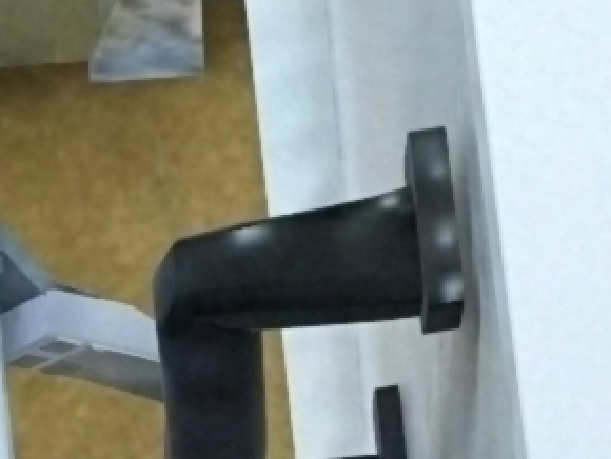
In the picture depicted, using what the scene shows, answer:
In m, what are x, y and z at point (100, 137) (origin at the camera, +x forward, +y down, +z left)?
(1.449, -0.033, 0.073)

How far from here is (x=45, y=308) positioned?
3.061 ft

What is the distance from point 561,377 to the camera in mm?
742

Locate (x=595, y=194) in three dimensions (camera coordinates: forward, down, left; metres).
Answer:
(0.755, -0.006, -0.053)

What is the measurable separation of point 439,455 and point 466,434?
0.190ft

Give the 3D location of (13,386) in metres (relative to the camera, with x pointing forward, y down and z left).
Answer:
(1.412, 0.054, 0.101)

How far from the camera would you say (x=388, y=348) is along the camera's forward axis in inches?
41.66

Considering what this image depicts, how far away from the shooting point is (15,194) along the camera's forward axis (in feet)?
4.723

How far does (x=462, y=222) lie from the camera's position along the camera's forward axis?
88.1cm

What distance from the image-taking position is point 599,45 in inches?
30.18

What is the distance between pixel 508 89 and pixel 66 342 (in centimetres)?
20.3

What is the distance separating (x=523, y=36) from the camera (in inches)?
30.19

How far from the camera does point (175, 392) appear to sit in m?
0.890

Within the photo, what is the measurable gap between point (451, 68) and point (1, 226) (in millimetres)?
116

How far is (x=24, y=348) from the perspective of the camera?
0.936m
